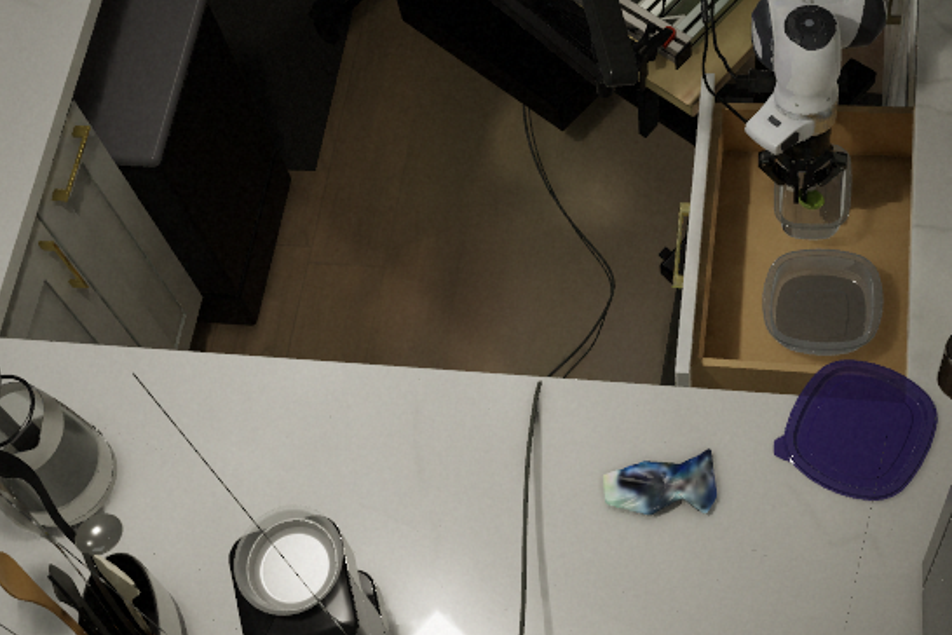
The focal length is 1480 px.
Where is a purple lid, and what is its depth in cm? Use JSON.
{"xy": [837, 457], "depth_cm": 192.7}
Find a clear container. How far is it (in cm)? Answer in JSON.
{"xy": [823, 311], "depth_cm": 225.4}
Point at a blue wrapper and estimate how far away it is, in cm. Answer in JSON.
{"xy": [646, 489], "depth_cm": 195.2}
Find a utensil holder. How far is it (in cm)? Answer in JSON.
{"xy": [117, 628], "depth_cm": 196.4}
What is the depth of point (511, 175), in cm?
336.1
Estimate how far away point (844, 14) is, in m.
2.043
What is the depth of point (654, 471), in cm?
196.1
